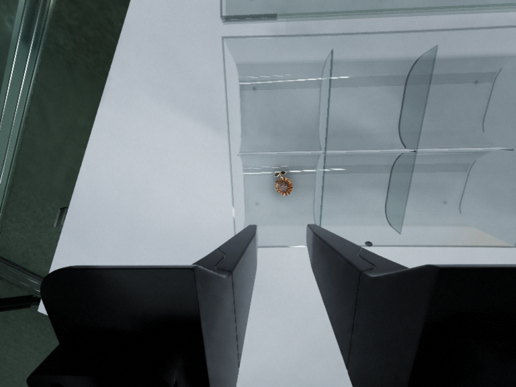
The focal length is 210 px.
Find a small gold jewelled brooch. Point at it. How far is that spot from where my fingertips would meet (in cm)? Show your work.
Where the fingertips would meet: pixel (282, 234), depth ≈ 11.0 cm
Small gold jewelled brooch: pixel (284, 186), depth ≈ 16.2 cm
Ahead = object depth − fingertip depth = 16.2 − 11.0 = 5.2 cm
Right of the fingertips ≈ 0.8 cm
Down from the fingertips ≈ -2.7 cm
Total distance = √(ahead² + right² + down²) = √(5.2² + 0.8² + (-2.7)²) = 5.9 cm
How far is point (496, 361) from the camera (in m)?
0.03
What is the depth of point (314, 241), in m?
0.09
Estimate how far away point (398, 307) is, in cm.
4.4
